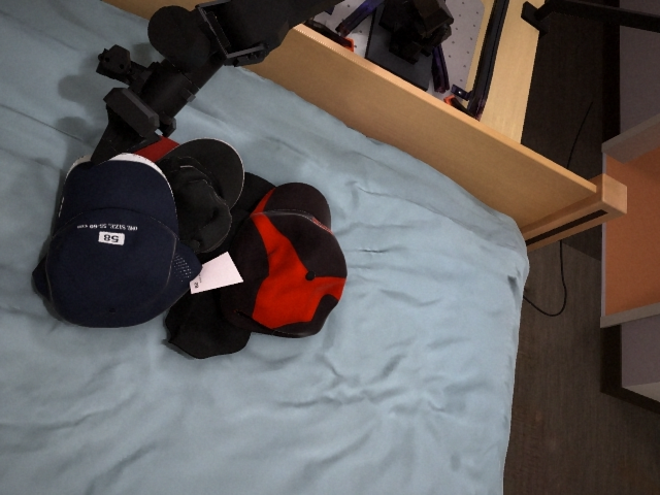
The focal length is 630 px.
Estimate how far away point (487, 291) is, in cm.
120.1
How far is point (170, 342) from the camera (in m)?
0.868
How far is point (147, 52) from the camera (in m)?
0.990
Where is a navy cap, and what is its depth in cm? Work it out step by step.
Position in the image: (126, 239)
Opposite edges: (97, 327), (154, 165)
Size in the image = sqrt((154 - 97)^2 + (327 - 165)^2) = 172 px
Real size ≈ 23.2 cm
Distance = focal length * real size / size in the image = 630 * 23.2 / 172 = 85.0 cm
